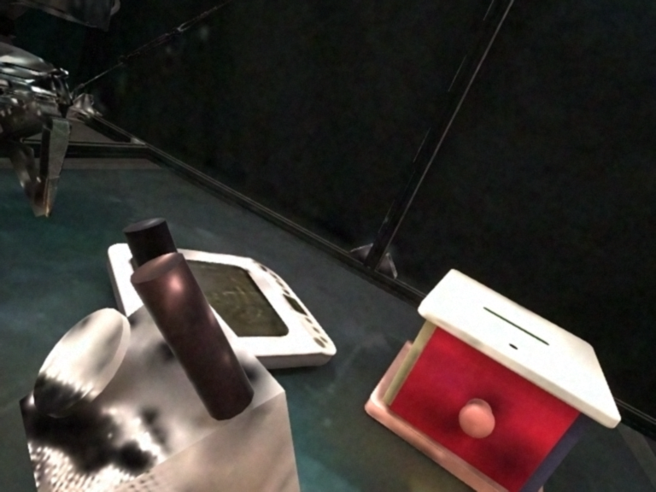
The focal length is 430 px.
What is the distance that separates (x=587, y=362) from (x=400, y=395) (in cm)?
16.1

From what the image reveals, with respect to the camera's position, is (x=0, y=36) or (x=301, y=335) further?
(x=301, y=335)

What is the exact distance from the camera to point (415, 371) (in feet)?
1.132

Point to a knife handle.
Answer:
(169,289)

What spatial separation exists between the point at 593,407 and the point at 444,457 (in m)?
0.114

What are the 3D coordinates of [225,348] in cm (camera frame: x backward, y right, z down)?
(-13.4, -3.2, 3.2)

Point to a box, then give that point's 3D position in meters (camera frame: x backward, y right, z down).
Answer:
(440,389), at (-0.339, 0.088, 0.113)

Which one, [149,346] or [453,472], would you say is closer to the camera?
[149,346]

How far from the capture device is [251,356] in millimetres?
156

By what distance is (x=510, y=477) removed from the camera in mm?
327

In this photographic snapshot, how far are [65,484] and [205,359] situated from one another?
0.065 m

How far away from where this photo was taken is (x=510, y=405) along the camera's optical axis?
0.319 m

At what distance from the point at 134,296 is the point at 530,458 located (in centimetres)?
31.7

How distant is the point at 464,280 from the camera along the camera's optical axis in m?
0.436

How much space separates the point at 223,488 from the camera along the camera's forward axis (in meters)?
0.152

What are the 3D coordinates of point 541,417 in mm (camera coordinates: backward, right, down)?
(-311, 154, 123)

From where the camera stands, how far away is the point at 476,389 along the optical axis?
12.90 inches

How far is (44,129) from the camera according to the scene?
1.034ft

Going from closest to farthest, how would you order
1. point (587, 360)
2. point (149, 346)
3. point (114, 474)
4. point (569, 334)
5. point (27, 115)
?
point (114, 474), point (149, 346), point (27, 115), point (587, 360), point (569, 334)
